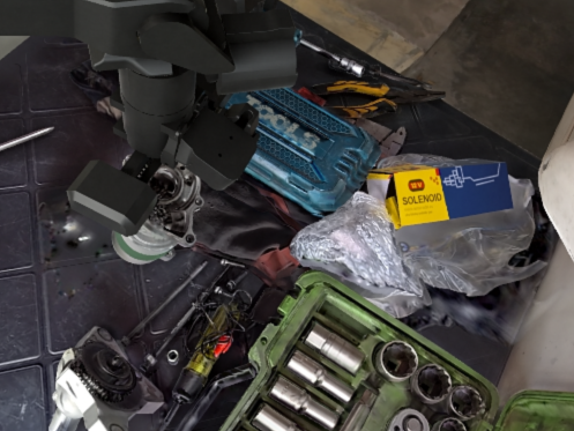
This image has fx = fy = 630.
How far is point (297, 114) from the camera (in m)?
0.772
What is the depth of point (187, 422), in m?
0.630
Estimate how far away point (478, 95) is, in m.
1.822
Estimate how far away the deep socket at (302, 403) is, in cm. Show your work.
True span: about 7.4 cm
Endpoints: (273, 386), (336, 424)
Span in pixels = sqrt((336 - 273)^2 + (424 - 386)^2) = 74 px
Depth = focal length * true span / span in pixels = 630 * 7.4 / 74 = 63.0 cm
